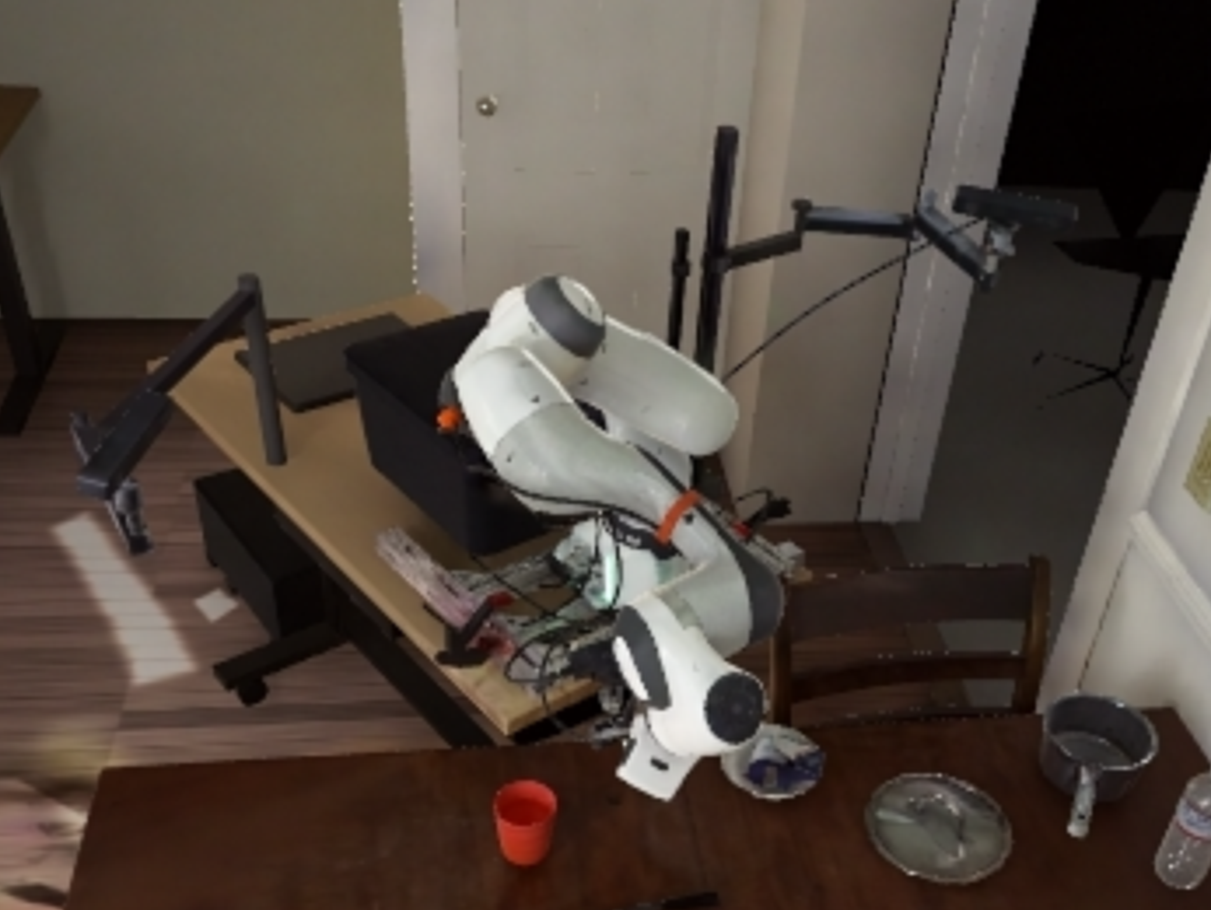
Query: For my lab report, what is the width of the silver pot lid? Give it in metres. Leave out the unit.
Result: 0.19
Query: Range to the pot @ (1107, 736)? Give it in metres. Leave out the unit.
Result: 1.87
